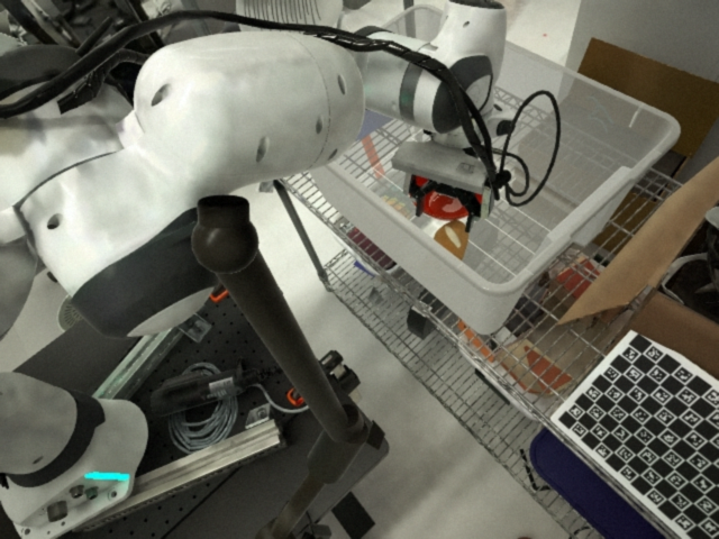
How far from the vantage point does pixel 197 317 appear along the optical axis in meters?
0.849

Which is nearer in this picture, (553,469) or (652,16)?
(553,469)

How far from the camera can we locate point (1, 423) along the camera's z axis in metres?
0.489

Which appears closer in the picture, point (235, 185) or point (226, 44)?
point (226, 44)

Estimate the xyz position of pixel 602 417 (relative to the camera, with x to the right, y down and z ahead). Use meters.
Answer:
(0.352, 0.214, 0.660)

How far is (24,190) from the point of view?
28.6 cm

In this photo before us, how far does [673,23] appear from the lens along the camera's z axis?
1.300 metres

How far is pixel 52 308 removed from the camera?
1.912 metres

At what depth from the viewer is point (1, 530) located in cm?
74.2

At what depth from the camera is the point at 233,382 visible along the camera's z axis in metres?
0.729

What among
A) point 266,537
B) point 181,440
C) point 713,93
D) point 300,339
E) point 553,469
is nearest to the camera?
point 300,339

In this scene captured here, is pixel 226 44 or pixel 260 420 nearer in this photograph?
pixel 226 44

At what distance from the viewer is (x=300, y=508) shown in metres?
0.411

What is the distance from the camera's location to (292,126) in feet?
1.042

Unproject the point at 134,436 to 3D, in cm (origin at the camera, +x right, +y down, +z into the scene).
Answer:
(-34.0, 25.2, 68.9)

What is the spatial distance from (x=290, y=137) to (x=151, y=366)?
0.645m

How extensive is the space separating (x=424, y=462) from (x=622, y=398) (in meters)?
0.854

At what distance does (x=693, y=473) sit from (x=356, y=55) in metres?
0.682

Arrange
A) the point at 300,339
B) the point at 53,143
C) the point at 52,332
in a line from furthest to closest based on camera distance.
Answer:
the point at 52,332
the point at 53,143
the point at 300,339

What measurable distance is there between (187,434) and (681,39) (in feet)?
5.319

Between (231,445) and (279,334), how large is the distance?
563 millimetres

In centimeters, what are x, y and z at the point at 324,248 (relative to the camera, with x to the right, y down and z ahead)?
(-14.1, -8.3, 182.3)

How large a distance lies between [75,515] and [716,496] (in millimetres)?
872
